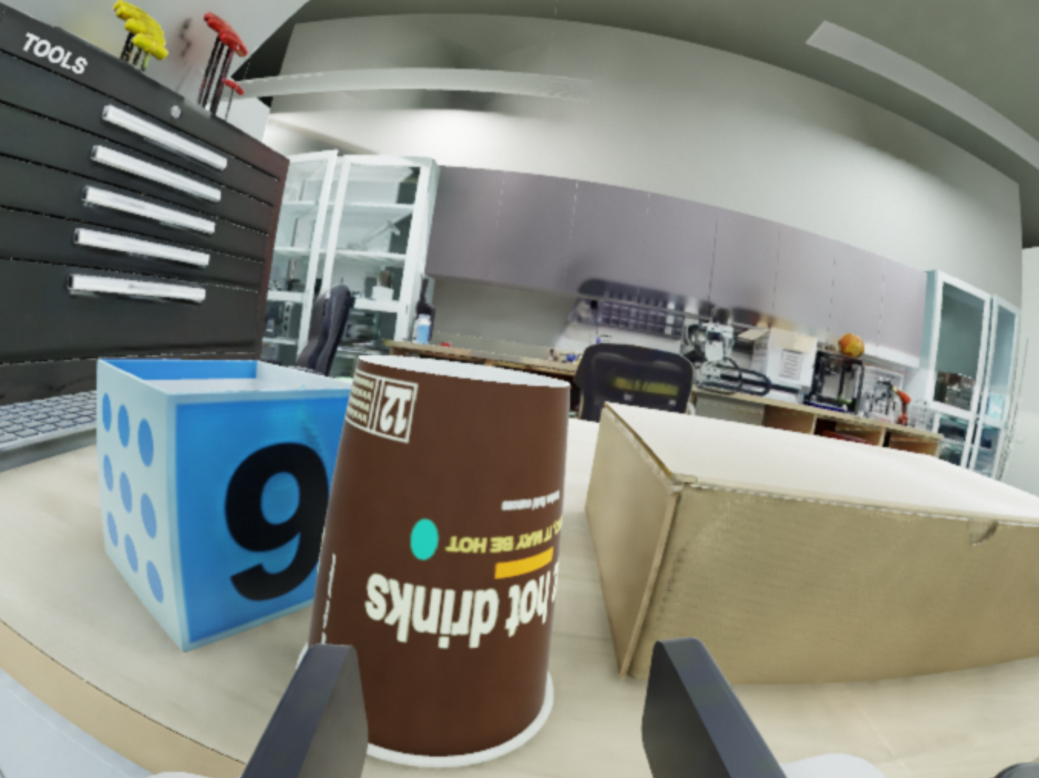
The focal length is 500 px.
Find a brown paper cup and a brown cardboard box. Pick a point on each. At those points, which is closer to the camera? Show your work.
Brown paper cup: pixel (462, 470), depth: about 11.5 cm
Brown cardboard box: pixel (892, 573), depth: about 14.8 cm
Depths: 11.5 < 14.8
Closer to the camera: brown paper cup
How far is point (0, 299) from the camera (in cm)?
33.7
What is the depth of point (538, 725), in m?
0.137
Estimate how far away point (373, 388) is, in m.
0.121
